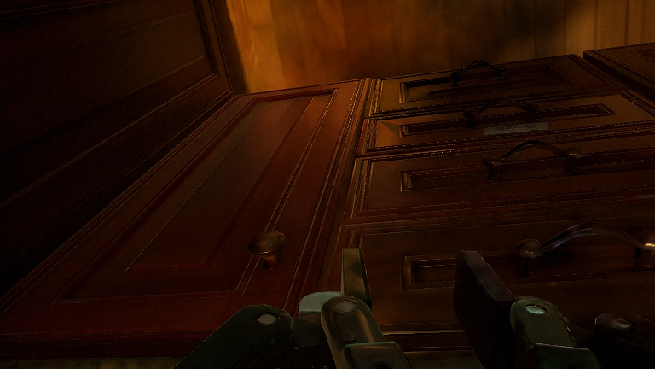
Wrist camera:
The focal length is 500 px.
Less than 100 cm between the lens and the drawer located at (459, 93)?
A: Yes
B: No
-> A: Yes
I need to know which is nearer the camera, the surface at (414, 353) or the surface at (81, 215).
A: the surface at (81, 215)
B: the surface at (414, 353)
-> B: the surface at (414, 353)
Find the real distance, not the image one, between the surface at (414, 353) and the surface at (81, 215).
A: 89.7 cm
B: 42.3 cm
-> B: 42.3 cm
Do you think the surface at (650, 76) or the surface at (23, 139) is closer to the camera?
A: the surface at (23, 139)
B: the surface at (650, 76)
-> A: the surface at (23, 139)
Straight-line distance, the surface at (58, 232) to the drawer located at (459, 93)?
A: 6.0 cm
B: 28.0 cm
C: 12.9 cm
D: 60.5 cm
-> D: 60.5 cm
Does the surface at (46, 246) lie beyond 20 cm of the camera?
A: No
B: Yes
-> B: Yes
